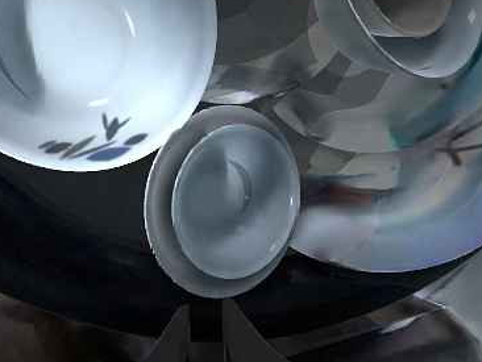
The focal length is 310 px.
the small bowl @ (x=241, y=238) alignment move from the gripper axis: right by 3 centimetres, down by 5 centimetres
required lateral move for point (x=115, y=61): left
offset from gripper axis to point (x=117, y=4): left by 6 centimetres, up by 12 centimetres
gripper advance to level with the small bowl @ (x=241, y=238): 14 centimetres
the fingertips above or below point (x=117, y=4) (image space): below
